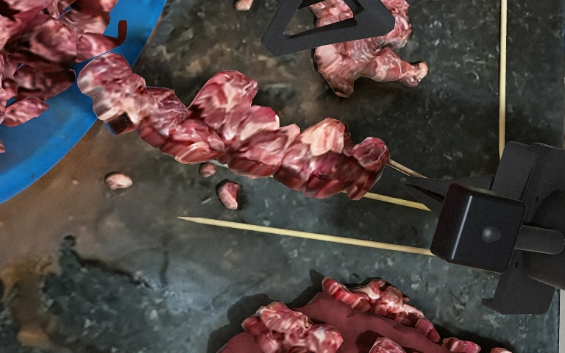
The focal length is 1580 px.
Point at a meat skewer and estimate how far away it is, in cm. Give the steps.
Position in the image: (205, 130)
Edge pixels: (77, 80), (417, 173)
Span in pixels = √((417 - 77)² + (173 - 80)²) = 352 px
Physical span ≈ 22.3 cm
Distance from the camera = focal length × physical span / span in pixels = 1580 × 22.3 / 352 = 100.1 cm
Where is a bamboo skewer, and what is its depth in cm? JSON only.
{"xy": [292, 234], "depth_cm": 114.4}
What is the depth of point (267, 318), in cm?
109.8
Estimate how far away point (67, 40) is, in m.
1.15
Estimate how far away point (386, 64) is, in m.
1.16
